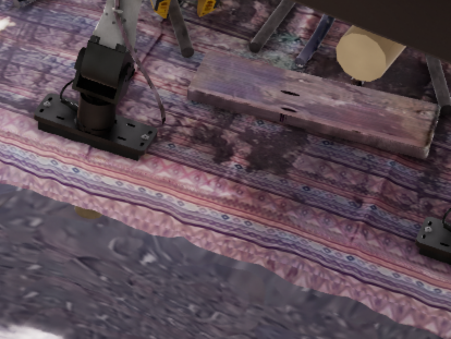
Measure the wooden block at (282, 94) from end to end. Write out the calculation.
Actual size ≈ 41.5 cm
Edges: (195, 73), (434, 132)
Size in the image = √((434 − 195)² + (132 − 73)²) = 246 px
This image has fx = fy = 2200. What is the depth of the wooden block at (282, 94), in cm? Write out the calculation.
Depth = focal length × actual size / size in the image = 2200 × 41.5 / 246 = 371.1 cm
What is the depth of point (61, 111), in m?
3.643
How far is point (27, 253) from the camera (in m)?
4.589
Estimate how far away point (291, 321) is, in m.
4.506
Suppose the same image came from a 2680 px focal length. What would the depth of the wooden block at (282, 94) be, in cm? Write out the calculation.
Depth = focal length × actual size / size in the image = 2680 × 41.5 / 246 = 452.1 cm
